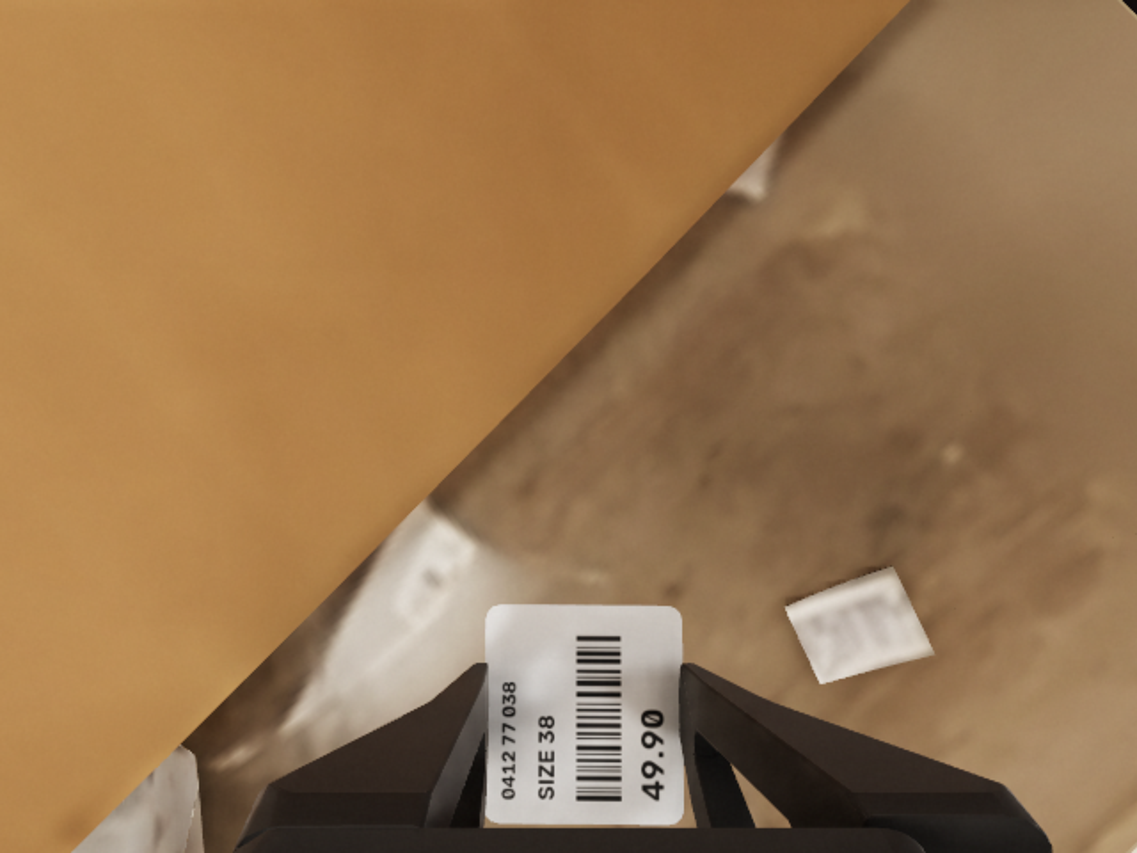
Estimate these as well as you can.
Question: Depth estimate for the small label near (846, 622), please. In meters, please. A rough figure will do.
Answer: 0.27 m

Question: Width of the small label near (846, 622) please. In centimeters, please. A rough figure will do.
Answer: 4 cm

